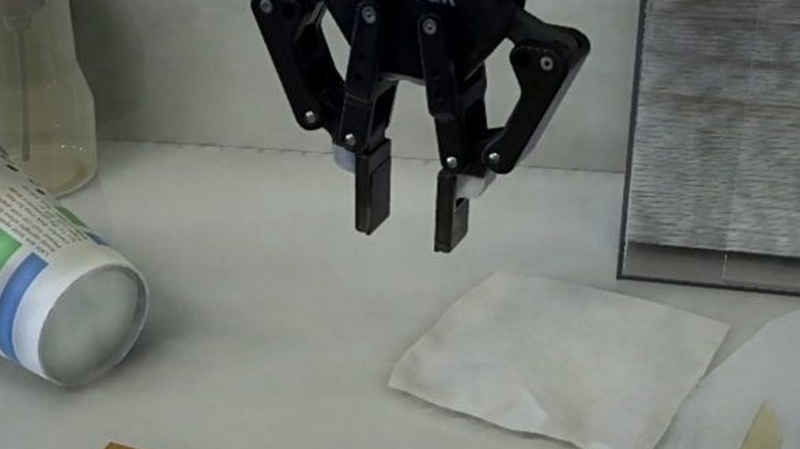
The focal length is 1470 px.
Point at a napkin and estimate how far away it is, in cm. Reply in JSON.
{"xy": [573, 358], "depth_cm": 66.8}
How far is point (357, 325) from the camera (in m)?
0.688
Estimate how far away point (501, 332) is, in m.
0.685
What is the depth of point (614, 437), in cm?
61.6
